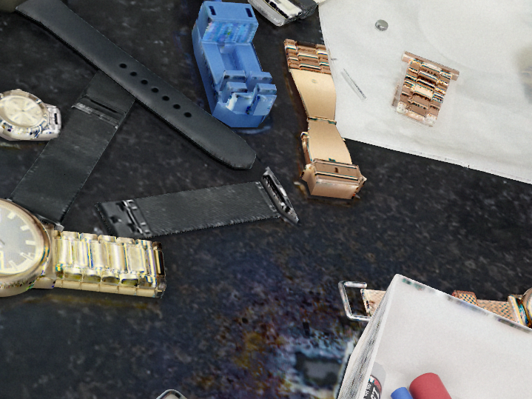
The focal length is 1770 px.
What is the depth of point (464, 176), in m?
0.841
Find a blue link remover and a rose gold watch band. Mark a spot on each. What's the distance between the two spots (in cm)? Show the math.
Blue link remover: pixel (240, 94), depth ≈ 81.0 cm
Rose gold watch band: pixel (317, 95), depth ≈ 84.6 cm
Offset in the image plane ≈ 3.8 cm
Depth offset = 84.6 - 81.0 = 3.6 cm
Total distance = √(offset in the image plane² + depth offset²) = √(3.8² + 3.6²) = 5.2 cm
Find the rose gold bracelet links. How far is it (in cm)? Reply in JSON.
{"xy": [431, 92], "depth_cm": 86.8}
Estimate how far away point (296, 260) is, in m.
0.771
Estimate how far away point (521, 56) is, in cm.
91.6
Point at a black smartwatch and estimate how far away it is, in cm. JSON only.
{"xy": [147, 91], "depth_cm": 81.5}
